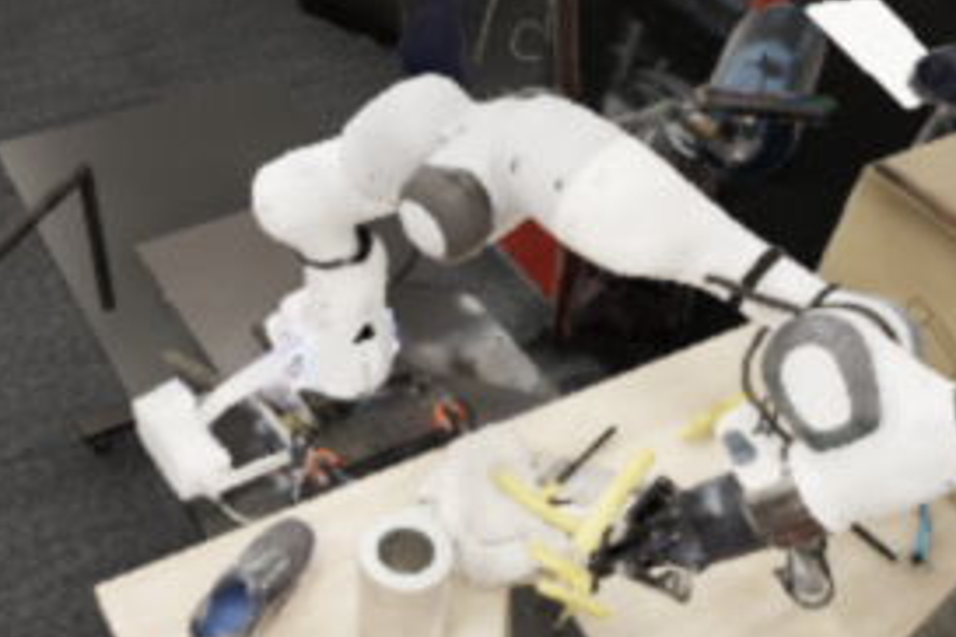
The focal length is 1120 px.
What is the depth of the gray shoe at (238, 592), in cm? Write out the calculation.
True size ≈ 8.1 cm
Edges: (218, 577), (272, 618)
Size in pixels = √((272 − 218)² + (618 − 577)²) = 68 px
Depth = focal length × true size ÷ size in pixels = 1120 × 8.1 ÷ 68 = 133.4 cm
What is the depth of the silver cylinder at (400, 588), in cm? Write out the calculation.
True size ≈ 9.6 cm
Edges: (357, 587), (447, 591)
Size in pixels = √((447 − 357)² + (591 − 587)²) = 90 px
Depth = focal length × true size ÷ size in pixels = 1120 × 9.6 ÷ 90 = 119.5 cm
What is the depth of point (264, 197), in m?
1.375
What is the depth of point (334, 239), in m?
1.418
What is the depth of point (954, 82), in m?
2.138
